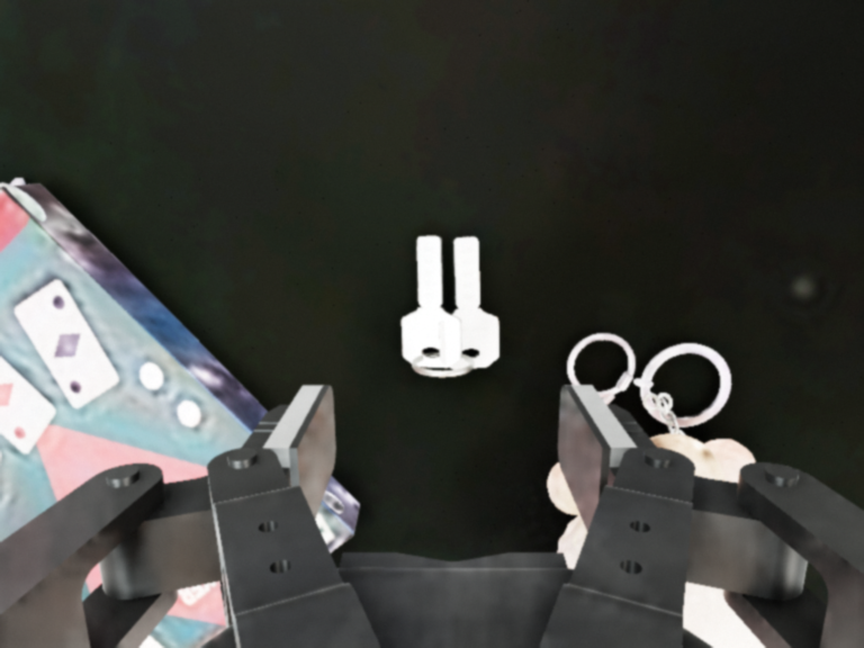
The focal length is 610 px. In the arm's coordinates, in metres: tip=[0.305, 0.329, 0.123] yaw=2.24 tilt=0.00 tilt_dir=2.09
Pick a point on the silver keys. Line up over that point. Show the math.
Silver keys: pixel (470, 325)
Spot straight below the gripper: (444, 366)
Offset right in the picture ≈ 0.009 m
Offset up in the picture ≈ 0.013 m
Picture right, in the arm's axes = (cos(yaw), sin(yaw)) = (cos(2.24), sin(2.24)) = (-0.620, 0.784)
Picture up, in the arm's axes = (-sin(yaw), cos(yaw)) = (-0.784, -0.620)
Move = offset right * picture right + offset up * picture up = 0.009 * (-0.620, 0.784) + 0.013 * (-0.784, -0.620) = (-0.016, -0.001) m
New position = tip + move = (0.305, 0.329) + (-0.016, -0.001) = (0.289, 0.328) m
Distance to move = sqrt((-0.016)^2 + (-0.001)^2) = 0.016 m
Lined up before moving (within 0.02 m)? 0.016 < 0.02, so yes
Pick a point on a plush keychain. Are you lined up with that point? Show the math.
Plush keychain: pixel (720, 466)
Spot straight below the gripper: (444, 366)
Offset right in the picture ≈ 0.084 m
Offset up in the picture ≈ -0.027 m
Picture right, in the arm's axes = (cos(yaw), sin(yaw)) = (cos(2.24), sin(2.24)) = (-0.620, 0.784)
Picture up, in the arm's axes = (-sin(yaw), cos(yaw)) = (-0.784, -0.620)
Move = offset right * picture right + offset up * picture up = 0.084 * (-0.620, 0.784) + (-0.027) * (-0.784, -0.620) = (-0.031, 0.083) m
New position = tip + move = (0.305, 0.329) + (-0.031, 0.083) = (0.274, 0.412) m
Distance to move = sqrt((-0.031)^2 + 0.083^2) = 0.089 m
Lined up (within 0.02 m)? 0.089 >= 0.02, so no
